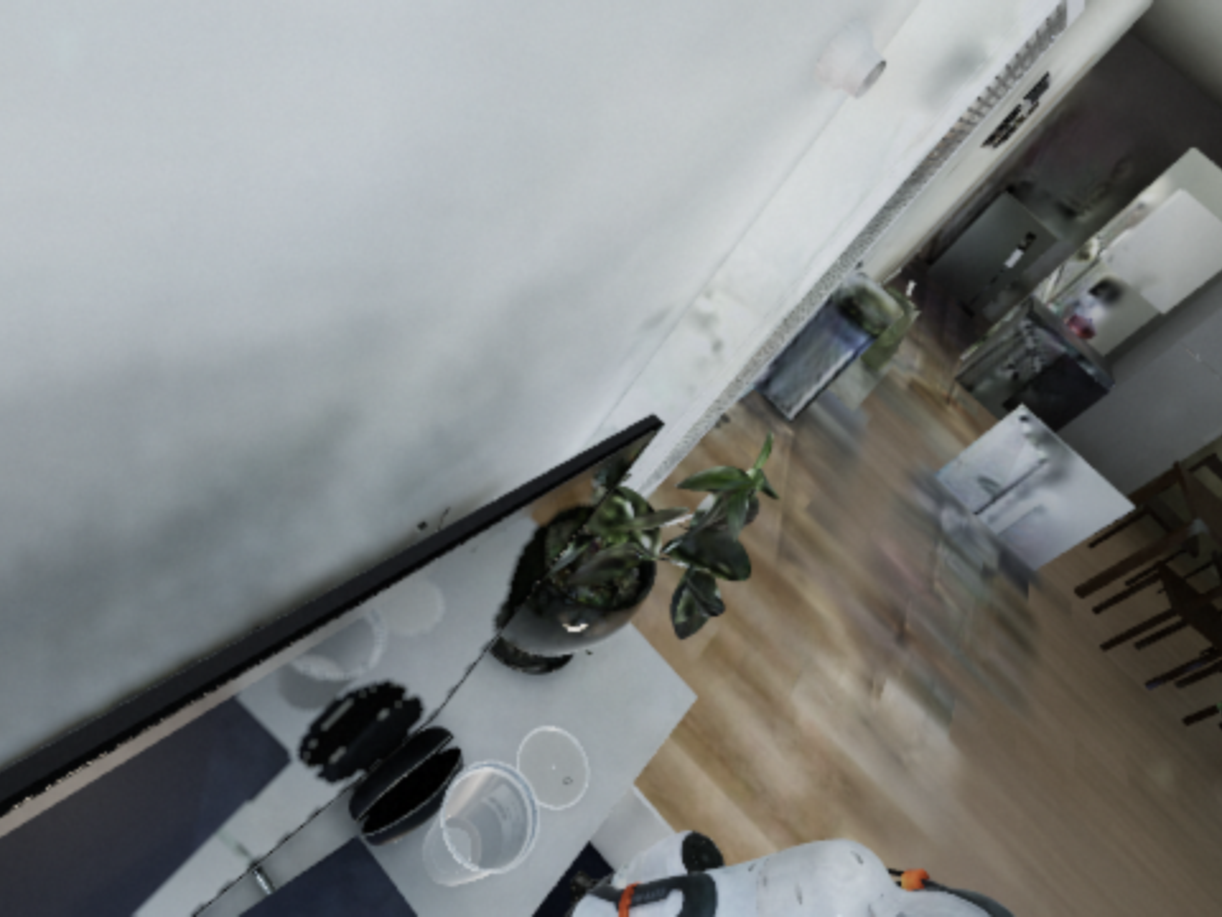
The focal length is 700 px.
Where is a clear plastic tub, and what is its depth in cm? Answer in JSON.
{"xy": [484, 826], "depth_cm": 88.2}
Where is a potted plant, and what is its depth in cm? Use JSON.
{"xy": [563, 607], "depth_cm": 91.5}
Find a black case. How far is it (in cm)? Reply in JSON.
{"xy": [413, 788], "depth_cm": 87.9}
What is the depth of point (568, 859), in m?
0.933
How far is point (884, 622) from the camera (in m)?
2.810
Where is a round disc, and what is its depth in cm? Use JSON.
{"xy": [558, 788], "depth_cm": 98.7}
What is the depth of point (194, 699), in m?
0.278
